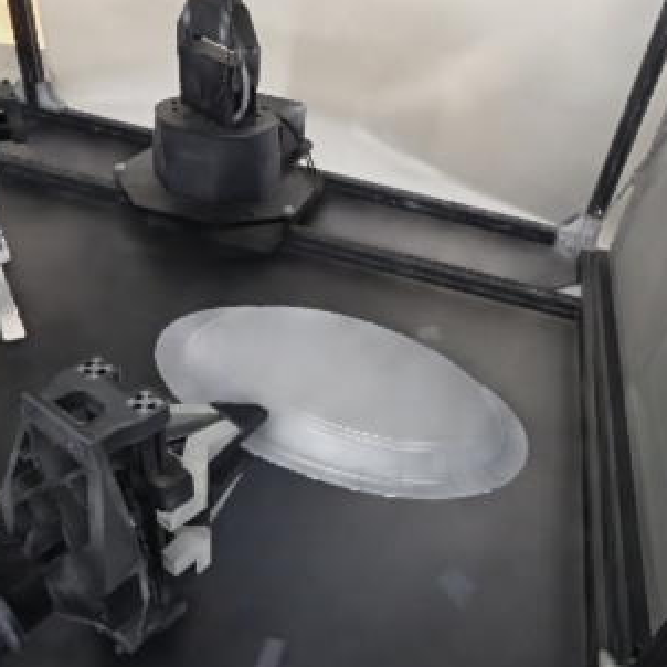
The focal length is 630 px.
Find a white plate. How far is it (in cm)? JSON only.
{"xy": [387, 407], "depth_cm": 39.4}
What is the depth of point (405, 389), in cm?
42.8
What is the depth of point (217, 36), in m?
0.587
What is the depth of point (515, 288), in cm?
64.6
